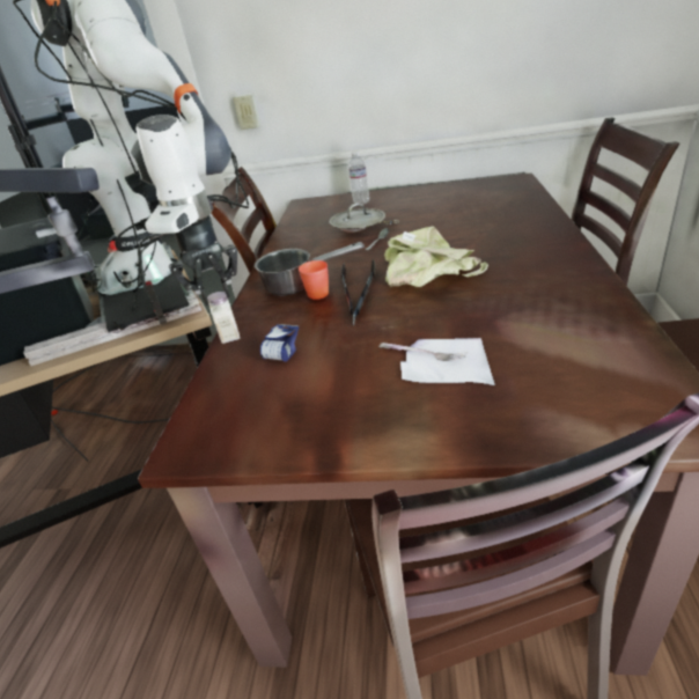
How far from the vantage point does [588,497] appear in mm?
642

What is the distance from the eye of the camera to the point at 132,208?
4.332ft

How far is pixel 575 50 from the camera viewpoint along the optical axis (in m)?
1.72

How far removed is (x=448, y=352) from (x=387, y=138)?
124.0cm

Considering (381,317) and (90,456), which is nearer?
(381,317)

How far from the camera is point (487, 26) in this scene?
170.1cm

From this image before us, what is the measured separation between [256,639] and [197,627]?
295 mm

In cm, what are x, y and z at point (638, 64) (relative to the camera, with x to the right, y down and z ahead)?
(101.9, -100.7, 172.2)

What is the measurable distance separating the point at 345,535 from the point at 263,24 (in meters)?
1.80

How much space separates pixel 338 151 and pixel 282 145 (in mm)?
227

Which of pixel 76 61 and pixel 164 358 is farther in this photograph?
pixel 164 358

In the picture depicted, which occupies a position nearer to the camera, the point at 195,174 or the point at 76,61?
the point at 195,174

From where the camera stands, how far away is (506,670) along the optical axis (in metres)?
1.21

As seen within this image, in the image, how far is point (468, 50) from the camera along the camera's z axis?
5.730 ft

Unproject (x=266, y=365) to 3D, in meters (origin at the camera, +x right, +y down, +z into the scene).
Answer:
(-0.183, 0.035, 1.091)

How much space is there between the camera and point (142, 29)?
1.08m

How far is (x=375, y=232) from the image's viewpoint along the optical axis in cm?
165.4
